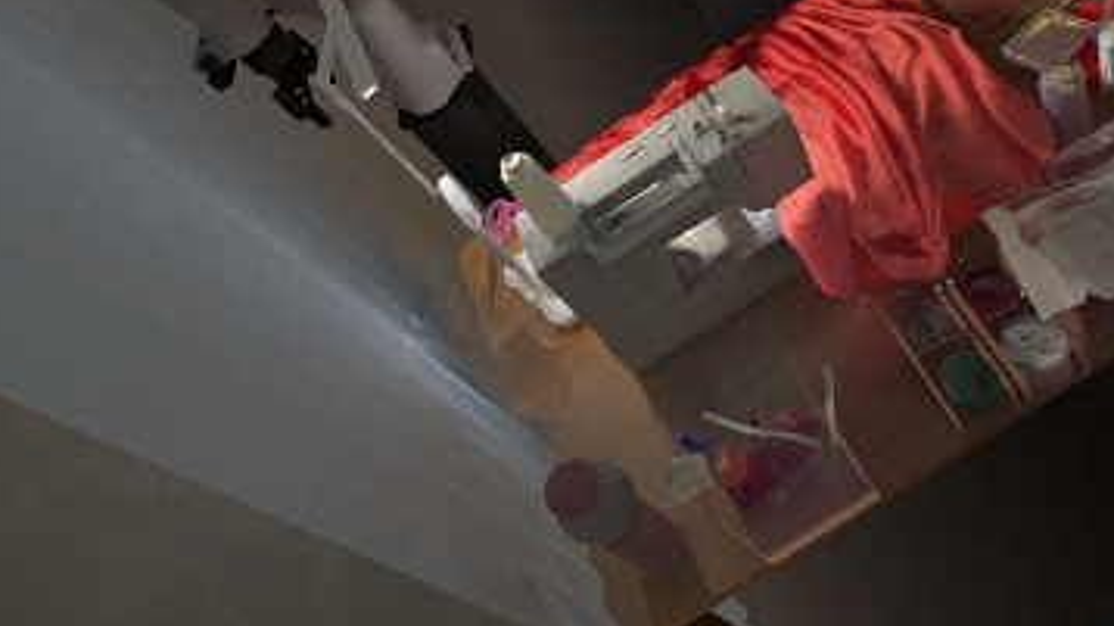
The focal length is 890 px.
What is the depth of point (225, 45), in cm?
119.7
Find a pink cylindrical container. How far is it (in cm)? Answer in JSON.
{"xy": [599, 487], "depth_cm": 94.4}
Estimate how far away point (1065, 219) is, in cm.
100.8
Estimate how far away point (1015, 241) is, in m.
1.027
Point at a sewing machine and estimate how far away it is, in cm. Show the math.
Position in the image: (645, 253)
Edges: (566, 303), (803, 146)
Size in the image = sqrt((803 - 566)^2 + (303 - 146)^2) = 284 px
Actual size: about 35.2 cm
Distance from the camera = focal length * actual size / size in the image = 890 * 35.2 / 284 = 110.3 cm
